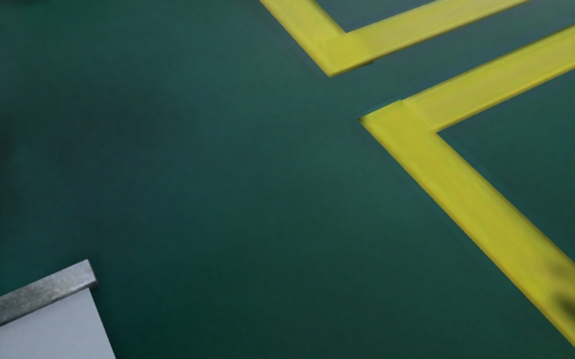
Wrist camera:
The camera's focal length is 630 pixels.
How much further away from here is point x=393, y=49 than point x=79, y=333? 8.3 cm
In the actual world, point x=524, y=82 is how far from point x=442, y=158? 5.6 cm
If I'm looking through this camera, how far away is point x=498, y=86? 25.5 cm
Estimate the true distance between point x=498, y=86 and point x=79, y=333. 18.2 cm
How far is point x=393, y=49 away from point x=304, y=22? 4.3 cm
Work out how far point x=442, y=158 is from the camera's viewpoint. 23.2 cm
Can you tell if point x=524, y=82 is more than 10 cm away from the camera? Yep
